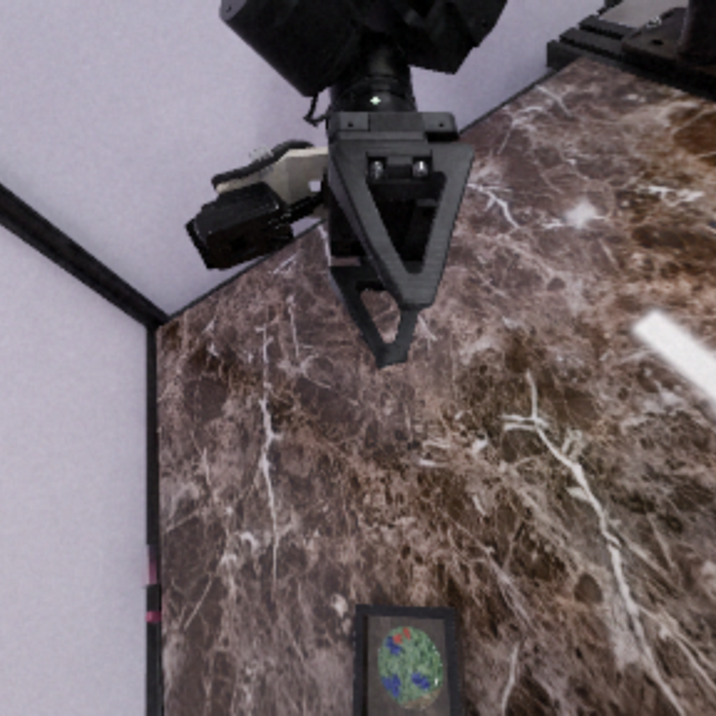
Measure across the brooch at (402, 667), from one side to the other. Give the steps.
Physical size ≈ 4.2 cm
Opposite edges: (378, 667), (442, 667)
Apparent size = 442 − 378 = 64 px
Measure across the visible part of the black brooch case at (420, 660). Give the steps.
Physical size ≈ 7.1 cm
Opposite edges: (353, 660), (462, 660)
Apparent size = 462 − 353 = 109 px
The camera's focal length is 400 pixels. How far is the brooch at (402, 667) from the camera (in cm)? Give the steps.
Distance = focal length × physical size ÷ apparent size = 400 × 4.2 ÷ 64 = 26.2 cm
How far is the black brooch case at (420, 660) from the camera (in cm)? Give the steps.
Distance = focal length × physical size ÷ apparent size = 400 × 7.1 ÷ 109 = 26.1 cm
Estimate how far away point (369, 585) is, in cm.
30.6
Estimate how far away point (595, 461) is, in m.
0.287
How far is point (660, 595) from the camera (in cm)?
23.9
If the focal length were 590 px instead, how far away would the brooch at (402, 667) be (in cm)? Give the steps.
Distance = focal length × physical size ÷ apparent size = 590 × 4.2 ÷ 64 = 38.7 cm
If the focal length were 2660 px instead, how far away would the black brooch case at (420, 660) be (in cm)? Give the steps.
Distance = focal length × physical size ÷ apparent size = 2660 × 7.1 ÷ 109 = 173.3 cm
